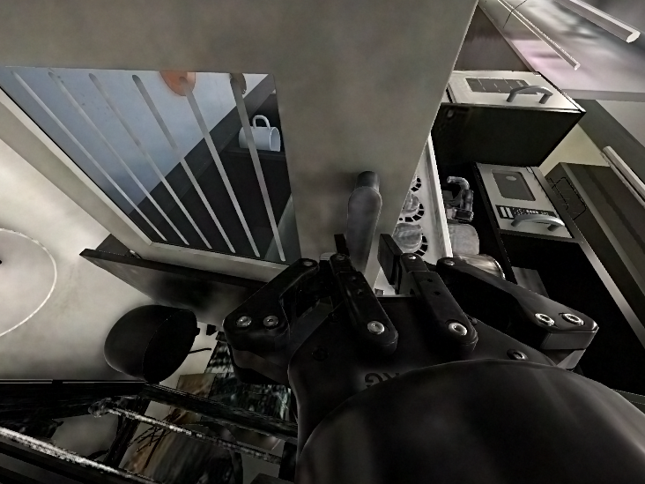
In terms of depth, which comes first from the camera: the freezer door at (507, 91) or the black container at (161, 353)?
black container
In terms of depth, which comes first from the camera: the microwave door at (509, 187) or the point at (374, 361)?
point at (374, 361)
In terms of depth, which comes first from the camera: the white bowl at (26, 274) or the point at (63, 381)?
white bowl at (26, 274)
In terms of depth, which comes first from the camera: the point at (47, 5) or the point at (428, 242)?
point at (47, 5)
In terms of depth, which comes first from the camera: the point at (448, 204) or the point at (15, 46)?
point at (15, 46)
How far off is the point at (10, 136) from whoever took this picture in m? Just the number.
0.17
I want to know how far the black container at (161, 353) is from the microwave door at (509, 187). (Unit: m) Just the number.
0.96
